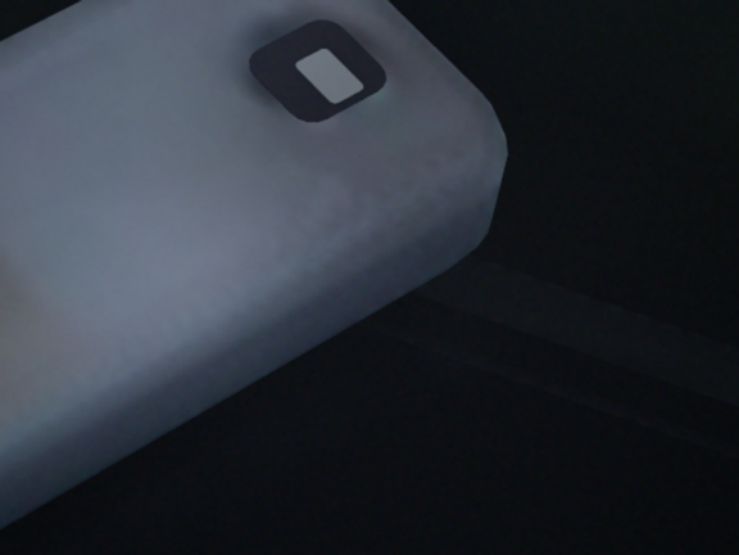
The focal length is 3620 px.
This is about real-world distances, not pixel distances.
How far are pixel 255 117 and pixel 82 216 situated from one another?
0.03 m

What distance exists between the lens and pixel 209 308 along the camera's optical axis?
533 millimetres

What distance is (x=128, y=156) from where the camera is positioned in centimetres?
54.7

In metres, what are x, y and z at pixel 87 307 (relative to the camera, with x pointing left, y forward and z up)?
(0.041, 0.528, -0.004)

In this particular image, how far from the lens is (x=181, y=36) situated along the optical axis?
22.17 inches

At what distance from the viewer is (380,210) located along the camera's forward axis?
1.801 feet

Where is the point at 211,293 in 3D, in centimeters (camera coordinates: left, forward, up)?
(2.3, 53.4, -0.2)

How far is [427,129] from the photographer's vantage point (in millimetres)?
558

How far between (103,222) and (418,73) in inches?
2.33

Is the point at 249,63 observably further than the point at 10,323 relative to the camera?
Yes

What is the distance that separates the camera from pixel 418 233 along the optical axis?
555mm

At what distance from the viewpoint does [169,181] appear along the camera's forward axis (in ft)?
1.79

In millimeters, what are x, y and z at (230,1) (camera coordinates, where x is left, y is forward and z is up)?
(22, 569, 43)

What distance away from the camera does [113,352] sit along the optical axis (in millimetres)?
525

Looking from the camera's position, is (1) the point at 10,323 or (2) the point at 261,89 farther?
(2) the point at 261,89

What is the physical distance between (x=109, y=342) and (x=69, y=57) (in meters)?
0.06

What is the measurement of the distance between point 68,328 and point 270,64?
0.06 meters

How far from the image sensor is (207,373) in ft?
1.77

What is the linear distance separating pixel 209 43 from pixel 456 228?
0.05 meters

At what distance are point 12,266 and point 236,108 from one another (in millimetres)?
47
